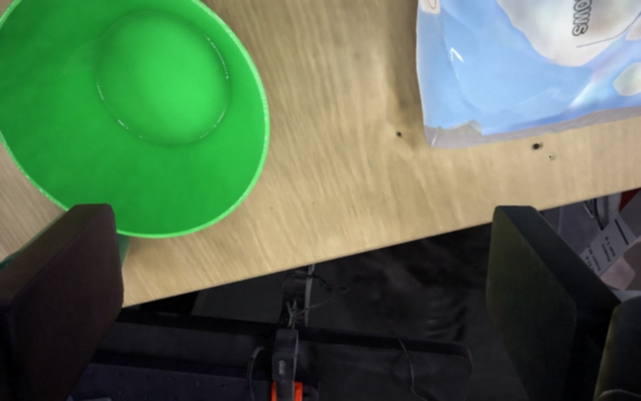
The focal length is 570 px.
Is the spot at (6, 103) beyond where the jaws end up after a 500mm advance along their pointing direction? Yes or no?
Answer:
No.
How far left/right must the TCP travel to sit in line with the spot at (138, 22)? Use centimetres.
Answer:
Left 10.9cm.
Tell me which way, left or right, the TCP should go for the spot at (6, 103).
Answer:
Left.
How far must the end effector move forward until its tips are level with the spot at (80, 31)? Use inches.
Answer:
Approx. 9.9in.
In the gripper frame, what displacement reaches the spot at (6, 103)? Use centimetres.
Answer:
Left 17.5cm, down 1.2cm and forward 21.9cm.
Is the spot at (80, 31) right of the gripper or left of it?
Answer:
Left.
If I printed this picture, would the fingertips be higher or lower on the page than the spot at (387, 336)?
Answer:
Higher.
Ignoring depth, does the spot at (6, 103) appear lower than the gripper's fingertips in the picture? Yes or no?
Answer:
No.
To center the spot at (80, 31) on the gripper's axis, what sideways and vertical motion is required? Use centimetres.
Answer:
Left 14.1cm and up 2.5cm.
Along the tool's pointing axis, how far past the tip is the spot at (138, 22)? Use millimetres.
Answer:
Approx. 263mm.
